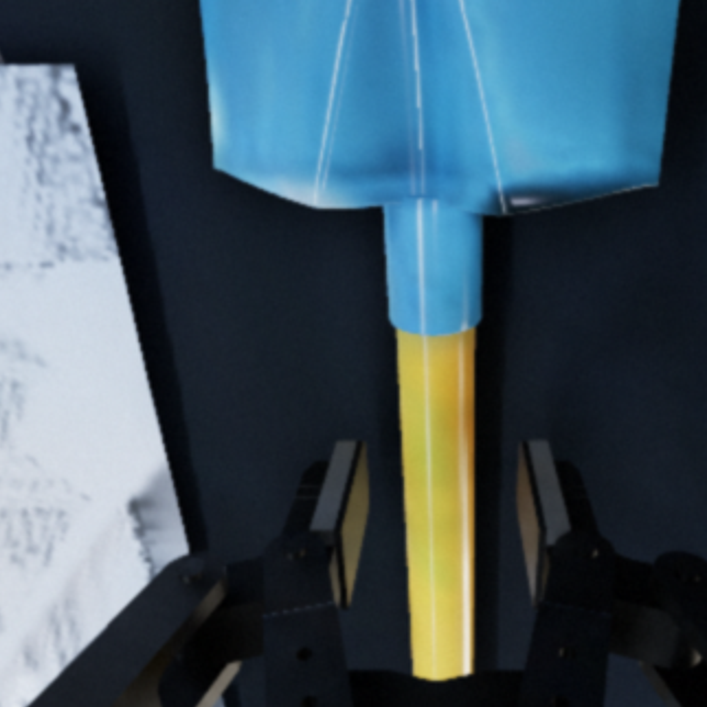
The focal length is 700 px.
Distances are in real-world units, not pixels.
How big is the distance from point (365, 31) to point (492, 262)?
0.208 feet

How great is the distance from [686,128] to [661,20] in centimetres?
4.0

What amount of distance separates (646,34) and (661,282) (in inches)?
2.65

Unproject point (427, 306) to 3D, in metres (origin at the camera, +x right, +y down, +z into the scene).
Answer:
(0.017, -0.011, 0.155)

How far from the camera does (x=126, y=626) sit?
0.125 metres

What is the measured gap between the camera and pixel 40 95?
6.10 inches

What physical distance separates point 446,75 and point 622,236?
0.063m

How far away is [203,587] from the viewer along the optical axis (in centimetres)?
13.2

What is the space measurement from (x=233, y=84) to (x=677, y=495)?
0.160 m

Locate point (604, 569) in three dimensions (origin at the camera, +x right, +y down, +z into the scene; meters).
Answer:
(0.048, 0.041, 0.125)

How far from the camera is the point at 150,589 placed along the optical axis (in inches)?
5.23

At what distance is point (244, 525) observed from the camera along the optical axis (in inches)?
8.32

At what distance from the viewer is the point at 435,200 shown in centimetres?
14.4

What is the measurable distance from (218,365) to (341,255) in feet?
0.145

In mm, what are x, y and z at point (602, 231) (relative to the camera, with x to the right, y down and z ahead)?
(62, -30, 164)

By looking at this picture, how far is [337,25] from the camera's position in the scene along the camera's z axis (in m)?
0.131

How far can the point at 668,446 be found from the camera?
0.613 ft

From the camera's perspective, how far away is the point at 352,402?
19.3cm
